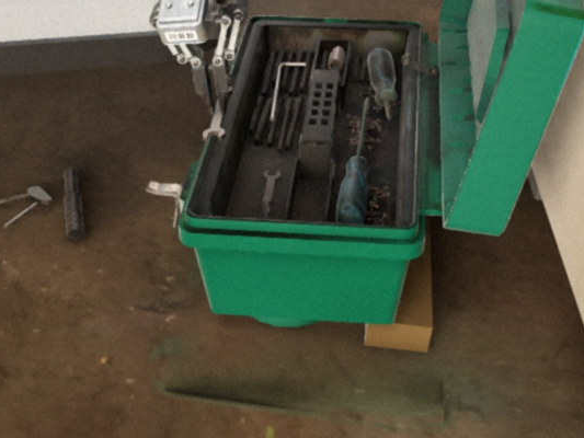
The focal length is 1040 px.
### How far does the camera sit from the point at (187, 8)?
approximately 0.905 m

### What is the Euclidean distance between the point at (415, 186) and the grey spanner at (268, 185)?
approximately 0.167 m

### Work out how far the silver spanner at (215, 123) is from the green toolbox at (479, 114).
approximately 0.267 m

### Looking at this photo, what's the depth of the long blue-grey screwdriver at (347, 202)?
approximately 1.003 m

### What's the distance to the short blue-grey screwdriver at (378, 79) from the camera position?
approximately 1.216 m

